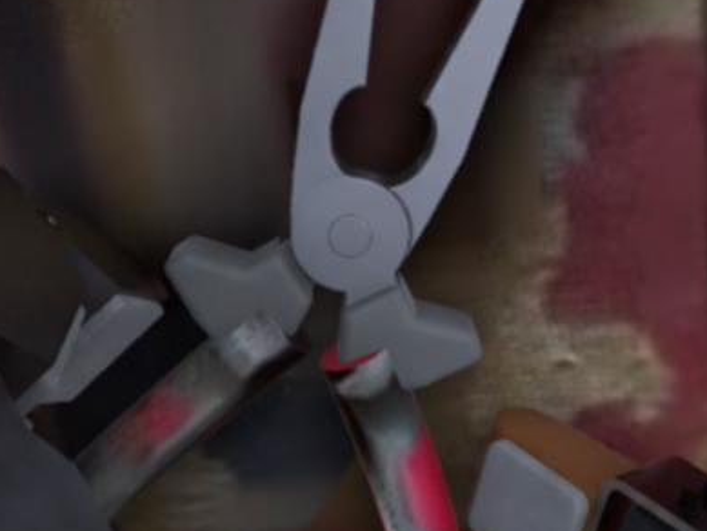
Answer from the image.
camera range to the point at (262, 333) (cm): 17.2
d(the point at (520, 440), the point at (199, 330)) (cm): 7.0
the point at (504, 522) depth (cm): 18.1
